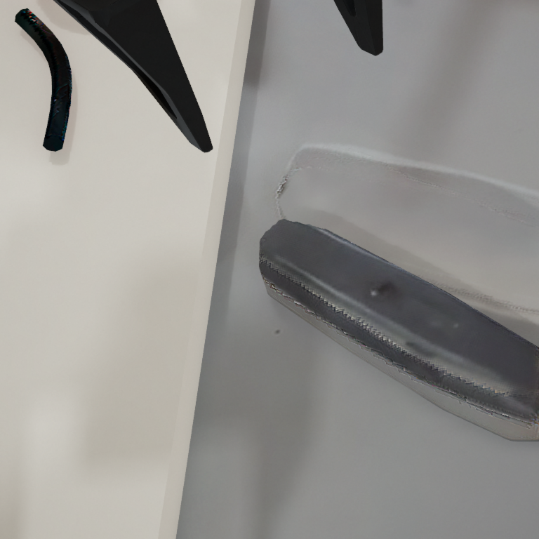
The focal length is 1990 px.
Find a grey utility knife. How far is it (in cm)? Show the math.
Location: (460, 380)
Edges: (380, 371), (432, 284)
Apparent span = √((432 - 380)² + (371 - 284)²) = 101 px
Real span ≈ 3.5 cm
Distance from the camera = focal length · real span / apparent span = 1990 · 3.5 / 101 = 69.0 cm
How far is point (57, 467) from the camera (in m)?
0.674
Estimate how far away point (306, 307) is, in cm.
71.1
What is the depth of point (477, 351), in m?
0.668
